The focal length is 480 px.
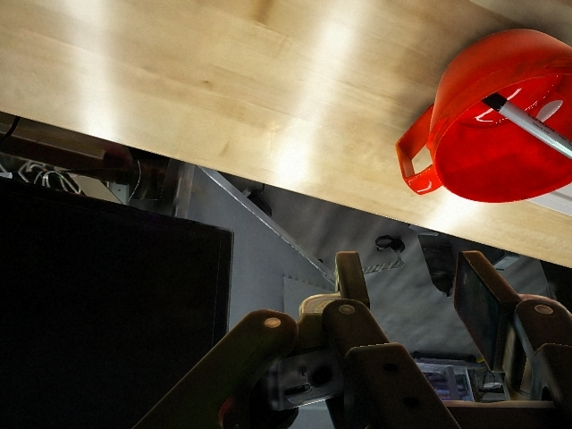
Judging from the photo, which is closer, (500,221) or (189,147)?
(189,147)

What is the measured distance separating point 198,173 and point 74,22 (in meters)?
1.21

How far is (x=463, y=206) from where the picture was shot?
55.7 cm

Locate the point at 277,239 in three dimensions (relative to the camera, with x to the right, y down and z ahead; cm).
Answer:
(-3.3, 9.6, 188.3)

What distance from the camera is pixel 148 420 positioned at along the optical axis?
0.08 meters

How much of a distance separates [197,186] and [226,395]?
148.3 cm

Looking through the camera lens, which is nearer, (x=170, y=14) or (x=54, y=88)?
(x=170, y=14)

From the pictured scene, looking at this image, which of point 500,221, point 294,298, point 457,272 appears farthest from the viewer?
point 294,298

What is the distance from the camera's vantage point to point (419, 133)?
0.44m

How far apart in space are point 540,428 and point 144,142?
0.44 metres

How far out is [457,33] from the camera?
0.38 m

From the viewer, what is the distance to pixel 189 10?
1.191 feet

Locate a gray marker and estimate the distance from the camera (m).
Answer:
[556, 140], 0.378 m

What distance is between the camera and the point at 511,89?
0.41m

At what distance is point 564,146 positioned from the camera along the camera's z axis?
37.6 cm

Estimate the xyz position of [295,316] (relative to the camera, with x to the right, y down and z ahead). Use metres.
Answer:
(0.035, 0.381, 1.795)

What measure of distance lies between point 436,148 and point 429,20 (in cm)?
9.9

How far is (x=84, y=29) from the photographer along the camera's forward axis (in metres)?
0.38
